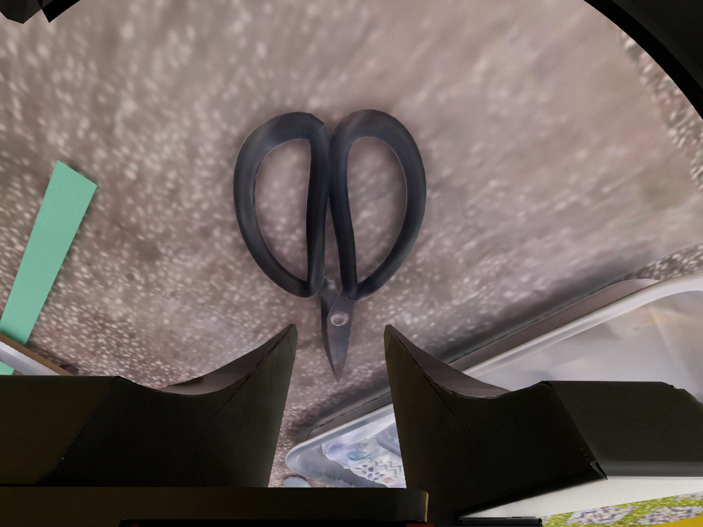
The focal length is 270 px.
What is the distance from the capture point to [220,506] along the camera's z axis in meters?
0.026

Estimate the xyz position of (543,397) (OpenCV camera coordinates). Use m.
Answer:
(0.025, 0.018, 0.036)

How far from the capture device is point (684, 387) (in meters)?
0.192

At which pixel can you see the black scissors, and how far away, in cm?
(336,160), 10.5 cm

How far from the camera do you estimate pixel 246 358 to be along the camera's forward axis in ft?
0.309

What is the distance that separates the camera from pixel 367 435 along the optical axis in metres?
0.212

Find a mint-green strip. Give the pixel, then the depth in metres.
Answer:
(51, 243), 0.132 metres

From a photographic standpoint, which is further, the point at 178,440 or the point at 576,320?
the point at 576,320

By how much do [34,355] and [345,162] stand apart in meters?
0.233

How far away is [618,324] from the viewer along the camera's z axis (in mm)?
160

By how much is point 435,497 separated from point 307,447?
0.516 ft

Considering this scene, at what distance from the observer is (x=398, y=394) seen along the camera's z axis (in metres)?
0.116

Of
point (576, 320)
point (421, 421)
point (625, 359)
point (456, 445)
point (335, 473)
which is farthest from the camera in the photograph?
point (335, 473)

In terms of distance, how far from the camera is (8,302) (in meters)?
0.153

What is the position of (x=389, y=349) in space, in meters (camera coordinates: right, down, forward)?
(0.019, 0.042, 0.133)

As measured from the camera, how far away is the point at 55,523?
2.5cm

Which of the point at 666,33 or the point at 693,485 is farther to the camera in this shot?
the point at 693,485

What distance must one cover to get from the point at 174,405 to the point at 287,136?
9.0cm

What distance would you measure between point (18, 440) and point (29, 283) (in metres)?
0.179
